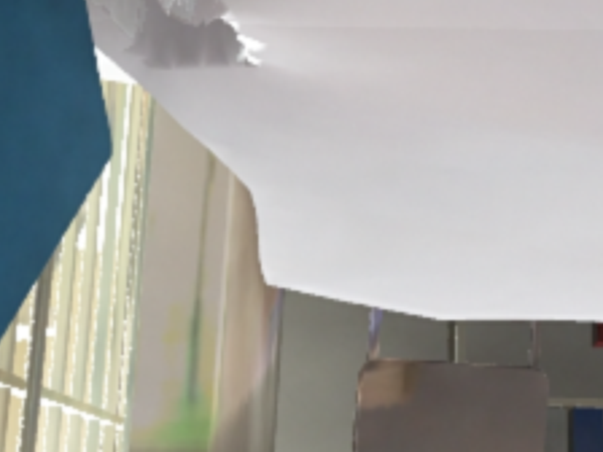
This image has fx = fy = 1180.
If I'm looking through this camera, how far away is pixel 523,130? Maybe 100 millimeters.
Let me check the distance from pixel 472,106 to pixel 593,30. Roughly 16 millimeters.
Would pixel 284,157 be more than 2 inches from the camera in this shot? Yes.
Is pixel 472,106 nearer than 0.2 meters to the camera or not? Yes.
